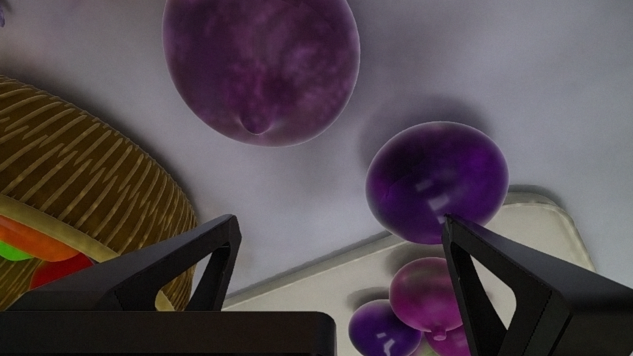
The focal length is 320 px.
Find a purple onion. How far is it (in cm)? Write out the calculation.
Position in the image: (429, 157)
Edge pixels: (369, 209), (503, 153)
Size in pixels = √((503 - 369)² + (209 - 153)²) = 145 px
Physical size ≈ 7.6 cm
Depth = focal length × physical size / size in pixels = 320 × 7.6 / 145 = 16.8 cm
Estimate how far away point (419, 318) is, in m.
0.259
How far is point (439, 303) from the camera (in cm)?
24.9
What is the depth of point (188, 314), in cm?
6.1
